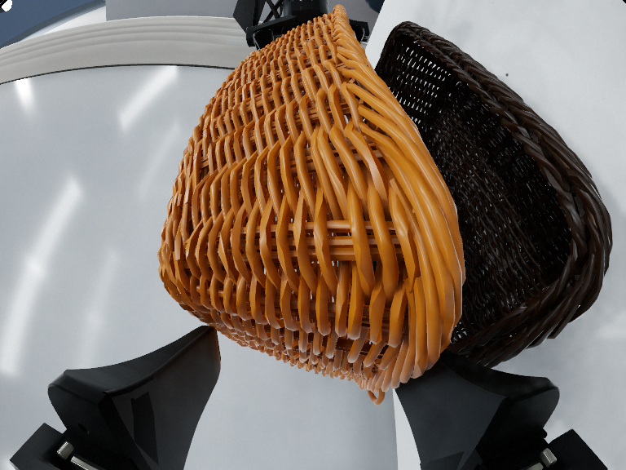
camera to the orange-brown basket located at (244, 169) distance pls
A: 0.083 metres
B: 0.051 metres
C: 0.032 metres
A
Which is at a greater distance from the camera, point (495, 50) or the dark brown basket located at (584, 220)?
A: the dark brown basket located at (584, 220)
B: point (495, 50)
B
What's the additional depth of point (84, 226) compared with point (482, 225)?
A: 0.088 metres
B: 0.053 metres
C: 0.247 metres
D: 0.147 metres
D
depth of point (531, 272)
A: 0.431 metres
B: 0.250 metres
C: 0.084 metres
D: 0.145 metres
D
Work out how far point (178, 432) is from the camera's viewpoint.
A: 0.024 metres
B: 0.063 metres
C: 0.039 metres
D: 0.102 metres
B
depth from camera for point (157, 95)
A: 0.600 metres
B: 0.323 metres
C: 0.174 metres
A
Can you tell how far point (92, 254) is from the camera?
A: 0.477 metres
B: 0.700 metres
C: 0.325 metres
C
